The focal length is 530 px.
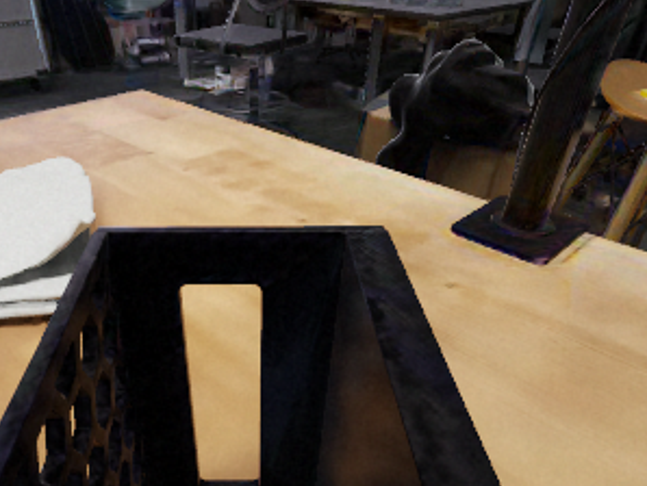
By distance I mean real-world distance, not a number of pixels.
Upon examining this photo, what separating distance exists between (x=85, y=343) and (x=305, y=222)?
338mm

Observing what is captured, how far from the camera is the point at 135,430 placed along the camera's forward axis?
0.157 meters

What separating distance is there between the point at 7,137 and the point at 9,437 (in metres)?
0.634

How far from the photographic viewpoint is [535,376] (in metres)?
0.304

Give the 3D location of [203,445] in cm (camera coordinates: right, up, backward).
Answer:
(-5.8, -9.7, -23.6)

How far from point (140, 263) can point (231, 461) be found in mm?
131

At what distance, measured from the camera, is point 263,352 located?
0.162 metres

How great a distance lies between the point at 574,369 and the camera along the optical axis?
0.312 meters

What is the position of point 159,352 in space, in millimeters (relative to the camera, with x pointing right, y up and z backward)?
(-52, -34, -157)

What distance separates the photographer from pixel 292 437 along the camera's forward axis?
182mm

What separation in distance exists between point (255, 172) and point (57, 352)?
0.461m

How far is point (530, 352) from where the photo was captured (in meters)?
0.323

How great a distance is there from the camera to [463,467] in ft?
0.259

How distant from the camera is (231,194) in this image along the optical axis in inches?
19.57

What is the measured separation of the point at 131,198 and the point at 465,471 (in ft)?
1.479

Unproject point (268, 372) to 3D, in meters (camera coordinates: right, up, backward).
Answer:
(-0.018, -0.042, -0.166)

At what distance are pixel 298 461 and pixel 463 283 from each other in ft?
0.754

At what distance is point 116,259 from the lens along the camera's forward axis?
0.460 ft
